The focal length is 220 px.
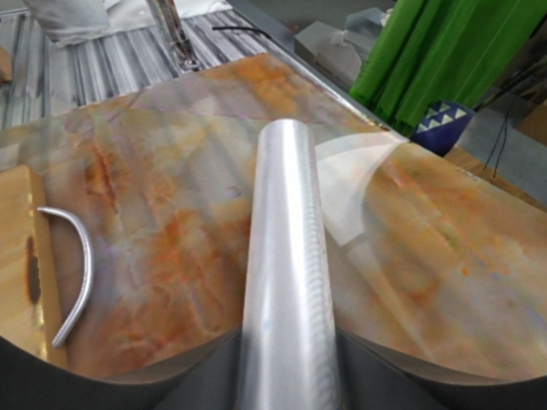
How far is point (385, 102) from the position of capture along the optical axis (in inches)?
43.22

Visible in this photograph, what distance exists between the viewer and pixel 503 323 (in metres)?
0.13

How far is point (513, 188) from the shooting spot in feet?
3.47

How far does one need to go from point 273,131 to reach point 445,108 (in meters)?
1.20

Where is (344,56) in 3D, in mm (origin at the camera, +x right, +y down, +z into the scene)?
(506, -1050, 1473)

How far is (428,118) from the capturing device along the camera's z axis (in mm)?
996

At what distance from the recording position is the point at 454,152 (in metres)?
1.20

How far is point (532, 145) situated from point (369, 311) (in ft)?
6.09

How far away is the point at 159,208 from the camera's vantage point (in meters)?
0.19

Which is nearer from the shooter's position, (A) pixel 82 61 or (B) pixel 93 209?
(B) pixel 93 209

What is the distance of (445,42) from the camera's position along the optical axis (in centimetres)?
100.2

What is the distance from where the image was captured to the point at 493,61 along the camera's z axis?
1099mm

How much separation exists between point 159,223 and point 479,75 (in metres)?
1.75

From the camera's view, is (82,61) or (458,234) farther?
(82,61)

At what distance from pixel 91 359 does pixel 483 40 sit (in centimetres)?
172.5

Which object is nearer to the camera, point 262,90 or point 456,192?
point 456,192

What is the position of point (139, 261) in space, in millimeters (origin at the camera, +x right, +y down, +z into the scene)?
(-100, 42, 169)

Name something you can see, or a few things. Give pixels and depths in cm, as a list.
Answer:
- shiny silver roll (299, 292): 8.9 cm
